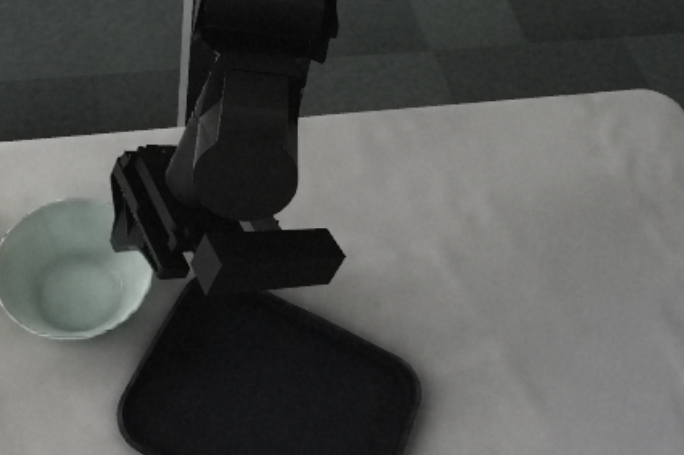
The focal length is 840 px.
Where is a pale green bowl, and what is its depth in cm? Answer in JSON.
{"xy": [65, 296], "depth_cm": 66.2}
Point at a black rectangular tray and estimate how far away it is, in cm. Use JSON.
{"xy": [316, 404], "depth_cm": 64.4}
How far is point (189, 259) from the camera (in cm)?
70.4
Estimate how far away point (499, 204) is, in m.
0.79
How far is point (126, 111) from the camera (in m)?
1.69
